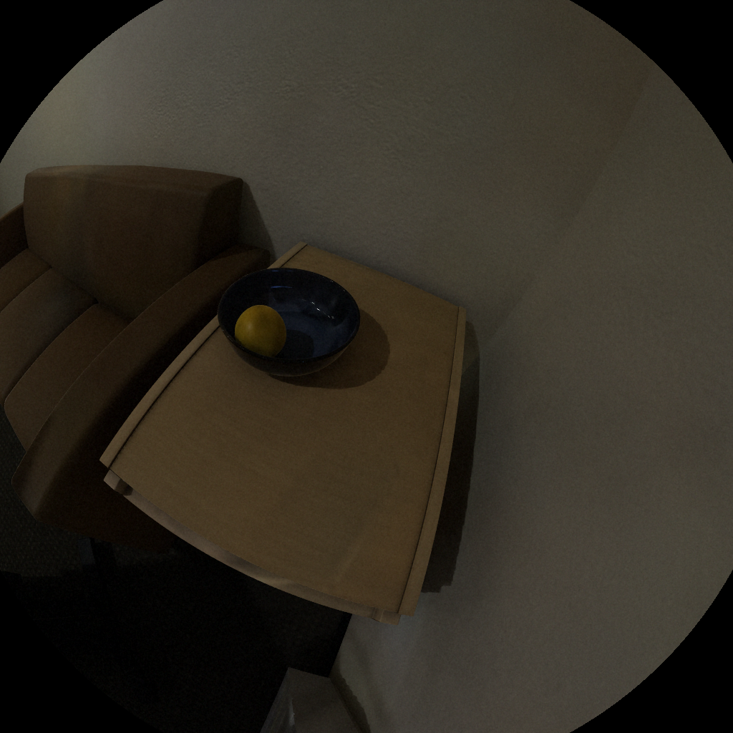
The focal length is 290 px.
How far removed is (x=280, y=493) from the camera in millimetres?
279

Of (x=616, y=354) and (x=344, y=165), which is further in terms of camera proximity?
(x=344, y=165)

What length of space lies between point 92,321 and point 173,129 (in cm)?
62.7

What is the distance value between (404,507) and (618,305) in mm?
359

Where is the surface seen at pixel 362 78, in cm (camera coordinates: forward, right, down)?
(33.3, -0.7, -51.6)

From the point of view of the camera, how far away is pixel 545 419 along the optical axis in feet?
1.113

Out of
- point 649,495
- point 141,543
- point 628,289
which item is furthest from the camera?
point 141,543

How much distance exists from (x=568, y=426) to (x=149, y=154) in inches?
44.63

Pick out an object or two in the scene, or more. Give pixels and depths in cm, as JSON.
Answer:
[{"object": "dark blue bowl", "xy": [317, 314], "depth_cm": 44.1}]

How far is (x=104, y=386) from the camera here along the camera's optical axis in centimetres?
31.6

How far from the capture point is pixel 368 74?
1.070 ft

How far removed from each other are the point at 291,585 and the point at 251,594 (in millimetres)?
705

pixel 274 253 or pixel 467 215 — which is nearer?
pixel 467 215

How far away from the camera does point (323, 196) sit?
0.533 meters

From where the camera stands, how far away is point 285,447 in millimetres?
314

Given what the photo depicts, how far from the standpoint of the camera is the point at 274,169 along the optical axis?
0.506 meters

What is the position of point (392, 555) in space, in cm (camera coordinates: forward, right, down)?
(26.6, 2.8, 20.5)

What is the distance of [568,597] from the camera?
15.8 centimetres
